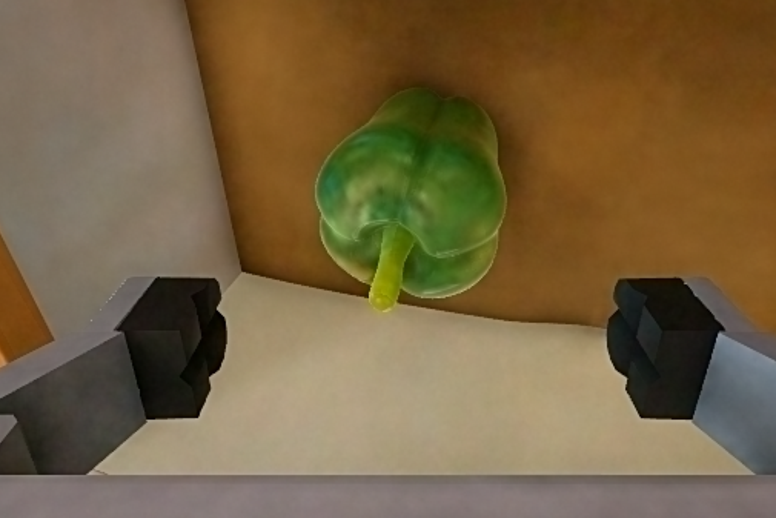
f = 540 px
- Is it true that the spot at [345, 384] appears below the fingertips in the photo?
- Yes.
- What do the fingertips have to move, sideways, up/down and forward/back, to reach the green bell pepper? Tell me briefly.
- Estimate: 0.4cm to the left, 1.0cm up and 2.7cm forward.
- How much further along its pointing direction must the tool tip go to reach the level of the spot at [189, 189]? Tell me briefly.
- About 8.0cm along the axis.
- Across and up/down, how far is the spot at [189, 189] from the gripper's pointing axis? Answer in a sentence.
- The sideways and vertical offset from the gripper's axis to the spot at [189, 189] is 7.3cm to the left and 1.2cm down.
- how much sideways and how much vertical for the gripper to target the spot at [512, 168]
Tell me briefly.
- 3.1cm to the right and 0.0cm up, then it's aligned.
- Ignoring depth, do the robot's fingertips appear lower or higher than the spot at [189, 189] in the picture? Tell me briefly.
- In the picture, the robot's fingertips appear lower than the spot at [189, 189].
